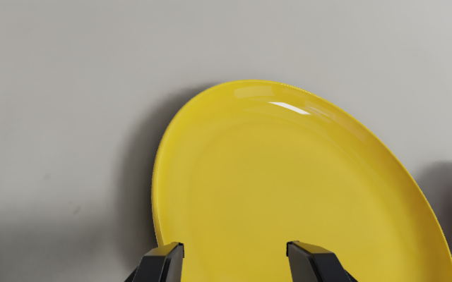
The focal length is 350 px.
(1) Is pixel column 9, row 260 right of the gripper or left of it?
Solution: Left.
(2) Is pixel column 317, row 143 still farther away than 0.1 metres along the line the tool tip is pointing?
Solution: Yep.
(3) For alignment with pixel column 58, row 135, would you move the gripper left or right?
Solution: Left.
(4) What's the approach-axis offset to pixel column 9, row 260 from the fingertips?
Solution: 0.020 metres.
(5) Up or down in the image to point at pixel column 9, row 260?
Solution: Down.
